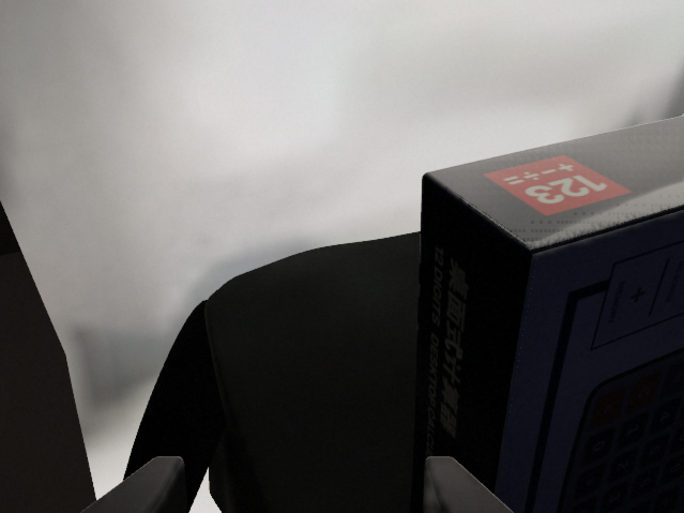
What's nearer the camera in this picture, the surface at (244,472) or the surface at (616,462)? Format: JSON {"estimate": "surface at (616,462)"}
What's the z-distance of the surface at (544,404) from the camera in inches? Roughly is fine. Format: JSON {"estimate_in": 6}
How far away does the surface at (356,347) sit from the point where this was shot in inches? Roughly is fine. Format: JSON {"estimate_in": 13}
